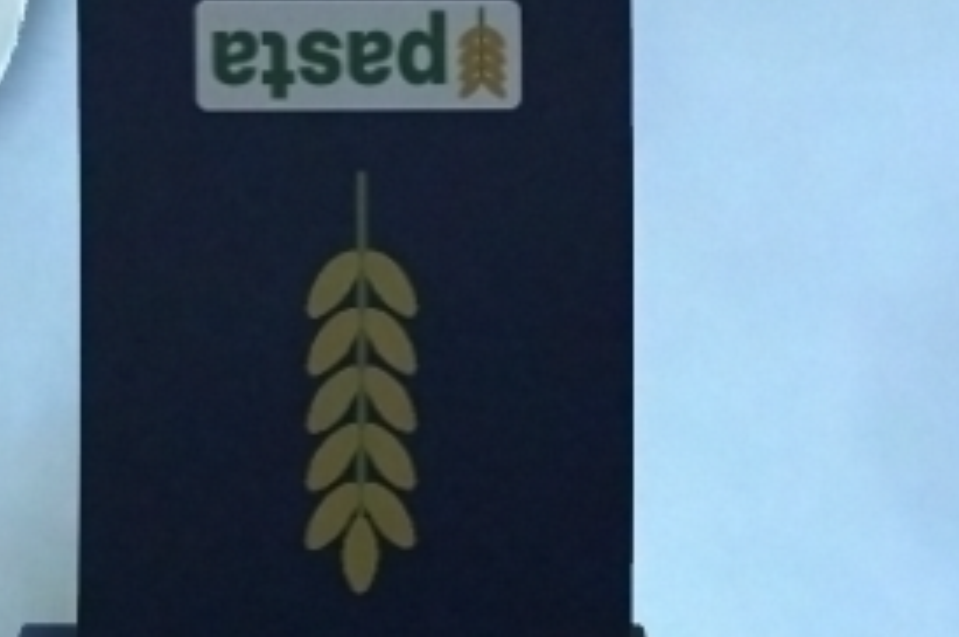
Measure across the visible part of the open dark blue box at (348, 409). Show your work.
True span ≈ 4.2 cm
Opposite edges: (80, 409), (632, 409)
Span in pixels = 632 - 80 = 552 px
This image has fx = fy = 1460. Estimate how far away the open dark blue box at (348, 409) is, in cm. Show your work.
Depth = focal length × true span / span in pixels = 1460 × 4.2 / 552 = 11.1 cm
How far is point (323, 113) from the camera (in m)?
0.112
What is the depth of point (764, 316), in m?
0.327
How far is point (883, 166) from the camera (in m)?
0.318
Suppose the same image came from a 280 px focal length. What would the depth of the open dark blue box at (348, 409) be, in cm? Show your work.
Depth = focal length × true span / span in pixels = 280 × 4.2 / 552 = 2.1 cm
